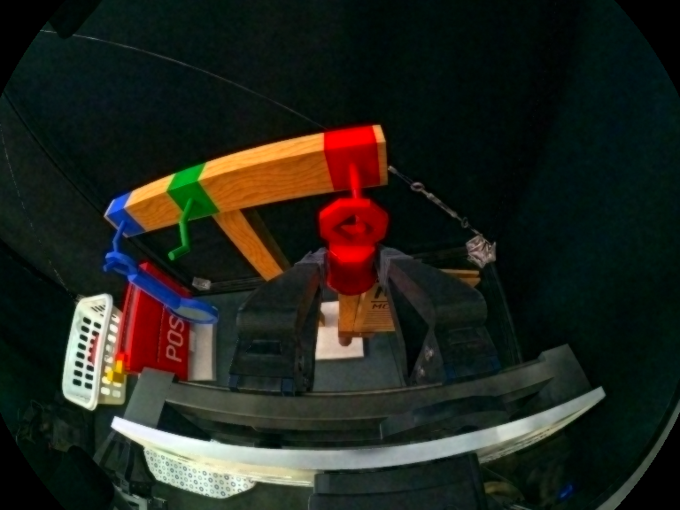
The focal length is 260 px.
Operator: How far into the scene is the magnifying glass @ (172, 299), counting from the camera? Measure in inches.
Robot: 8.5 in
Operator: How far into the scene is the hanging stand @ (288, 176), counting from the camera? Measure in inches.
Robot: 6.0 in
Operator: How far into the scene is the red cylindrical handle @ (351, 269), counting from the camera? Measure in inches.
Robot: 5.4 in
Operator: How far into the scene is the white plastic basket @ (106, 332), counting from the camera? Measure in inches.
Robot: 15.1 in
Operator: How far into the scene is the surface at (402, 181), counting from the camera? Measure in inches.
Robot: 12.7 in
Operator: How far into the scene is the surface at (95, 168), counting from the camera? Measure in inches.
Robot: 9.0 in
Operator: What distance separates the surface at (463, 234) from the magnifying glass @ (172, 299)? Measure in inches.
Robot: 17.9 in
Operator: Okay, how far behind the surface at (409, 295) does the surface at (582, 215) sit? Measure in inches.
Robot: 3.5 in
